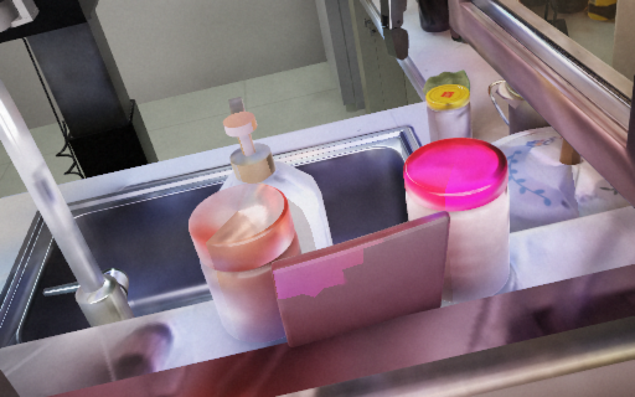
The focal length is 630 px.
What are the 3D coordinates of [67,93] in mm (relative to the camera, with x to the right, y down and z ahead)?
(-514, -216, 1300)

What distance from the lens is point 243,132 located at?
1.751 feet

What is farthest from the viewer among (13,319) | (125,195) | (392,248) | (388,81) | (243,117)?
(388,81)

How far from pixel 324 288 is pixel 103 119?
103.8cm

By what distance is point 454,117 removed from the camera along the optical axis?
95.5 centimetres

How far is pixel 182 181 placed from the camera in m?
1.07

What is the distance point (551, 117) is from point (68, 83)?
1.01 m

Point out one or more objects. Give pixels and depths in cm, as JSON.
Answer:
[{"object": "sink tap", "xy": [107, 295], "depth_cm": 71.4}, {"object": "pinkish rectangular slab", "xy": [324, 284], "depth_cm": 44.0}]

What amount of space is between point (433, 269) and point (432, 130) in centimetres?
56.1

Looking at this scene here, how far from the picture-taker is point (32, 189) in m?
0.63

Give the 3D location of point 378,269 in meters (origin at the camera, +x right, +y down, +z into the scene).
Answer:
(0.043, 0.050, 0.443)

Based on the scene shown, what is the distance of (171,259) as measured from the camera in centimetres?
112.4

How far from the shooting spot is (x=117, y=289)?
0.73 m

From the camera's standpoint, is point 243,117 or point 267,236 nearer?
point 267,236

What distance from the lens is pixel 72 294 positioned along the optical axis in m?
1.02

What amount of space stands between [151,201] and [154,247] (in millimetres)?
93

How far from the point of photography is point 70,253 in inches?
26.83

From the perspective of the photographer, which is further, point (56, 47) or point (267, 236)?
point (56, 47)
